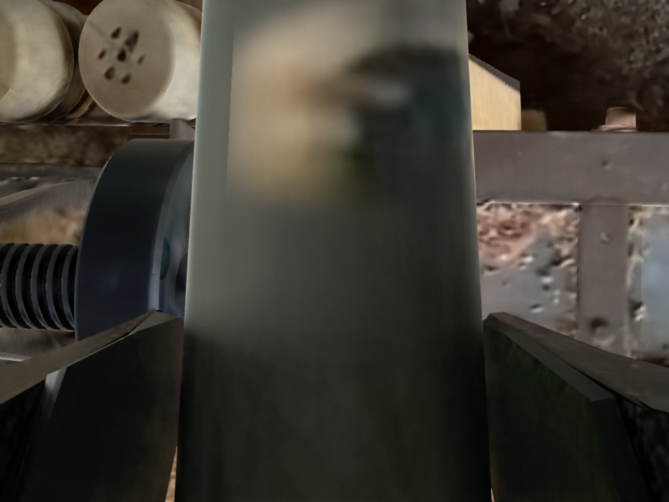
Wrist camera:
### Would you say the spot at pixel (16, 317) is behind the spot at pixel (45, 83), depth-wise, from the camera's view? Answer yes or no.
No

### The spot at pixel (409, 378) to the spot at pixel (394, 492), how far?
15 millimeters

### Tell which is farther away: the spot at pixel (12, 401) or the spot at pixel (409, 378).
The spot at pixel (409, 378)

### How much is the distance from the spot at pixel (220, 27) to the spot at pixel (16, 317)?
162 millimeters

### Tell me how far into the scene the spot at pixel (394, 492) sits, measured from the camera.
100 millimeters

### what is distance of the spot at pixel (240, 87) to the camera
113 millimeters

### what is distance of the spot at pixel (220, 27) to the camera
118 millimeters

